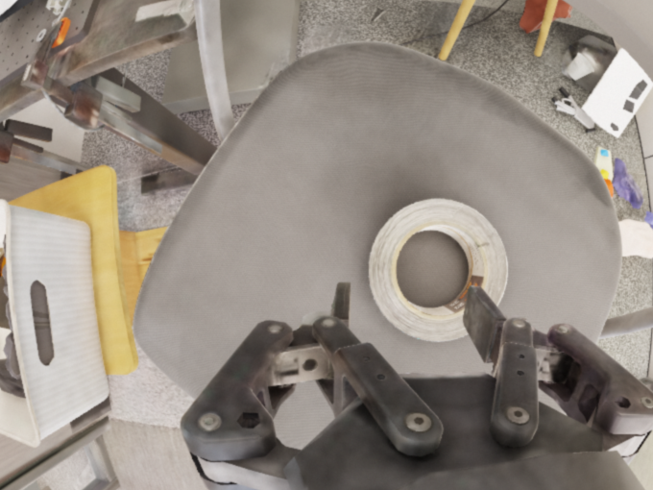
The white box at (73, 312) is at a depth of 380 mm.
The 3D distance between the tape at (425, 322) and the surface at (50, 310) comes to 437 mm.
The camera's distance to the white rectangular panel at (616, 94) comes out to 869 mm.
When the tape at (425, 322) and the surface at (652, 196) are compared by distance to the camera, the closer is the tape at (425, 322).
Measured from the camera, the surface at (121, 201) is 1170 mm away.
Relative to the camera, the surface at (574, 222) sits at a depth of 302 mm.
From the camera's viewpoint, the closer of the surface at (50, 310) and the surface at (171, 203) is the surface at (50, 310).
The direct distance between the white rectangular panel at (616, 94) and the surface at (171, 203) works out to 1675 mm.
